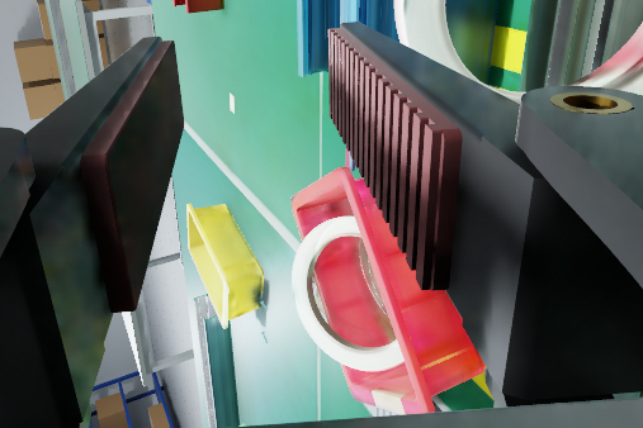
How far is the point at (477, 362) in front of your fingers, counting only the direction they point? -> approximately 0.11 meters
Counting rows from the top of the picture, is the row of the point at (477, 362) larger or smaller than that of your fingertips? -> larger
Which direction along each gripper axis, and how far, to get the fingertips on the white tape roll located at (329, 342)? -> right 0.06 meters, down 0.24 meters, forward 0.17 meters
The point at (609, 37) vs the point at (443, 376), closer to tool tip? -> the point at (609, 37)
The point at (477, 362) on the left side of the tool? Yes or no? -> no
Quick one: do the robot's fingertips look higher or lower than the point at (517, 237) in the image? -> higher
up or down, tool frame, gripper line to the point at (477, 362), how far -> down 0.20 meters
